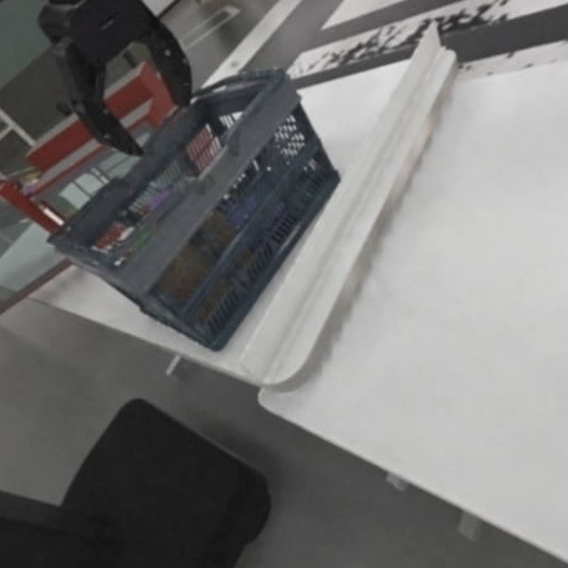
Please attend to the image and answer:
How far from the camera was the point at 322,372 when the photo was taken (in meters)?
0.423

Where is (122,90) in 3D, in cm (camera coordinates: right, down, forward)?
(-28.3, -34.0, 70.3)

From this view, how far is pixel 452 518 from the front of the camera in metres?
0.862

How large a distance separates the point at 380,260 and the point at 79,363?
2.048 meters

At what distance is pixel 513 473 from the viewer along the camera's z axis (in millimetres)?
282

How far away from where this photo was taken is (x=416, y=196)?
1.698 feet

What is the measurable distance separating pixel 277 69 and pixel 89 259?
0.971ft

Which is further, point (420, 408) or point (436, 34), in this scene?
point (436, 34)

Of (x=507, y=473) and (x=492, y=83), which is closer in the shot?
(x=507, y=473)

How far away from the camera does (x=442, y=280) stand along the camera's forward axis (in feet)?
1.369

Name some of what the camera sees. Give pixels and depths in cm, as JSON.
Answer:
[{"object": "dark basket", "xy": [152, 256], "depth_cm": 37.3}, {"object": "white divider bar", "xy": [290, 298], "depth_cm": 41.7}]

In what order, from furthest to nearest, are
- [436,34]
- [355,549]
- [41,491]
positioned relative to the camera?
[41,491]
[355,549]
[436,34]

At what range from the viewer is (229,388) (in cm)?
144.2

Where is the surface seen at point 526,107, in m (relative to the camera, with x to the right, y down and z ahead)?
(0.323, -0.234, 0.515)

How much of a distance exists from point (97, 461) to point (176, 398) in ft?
1.423

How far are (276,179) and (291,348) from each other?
206 millimetres

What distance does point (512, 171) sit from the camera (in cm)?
46.0

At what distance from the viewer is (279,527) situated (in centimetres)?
104.5
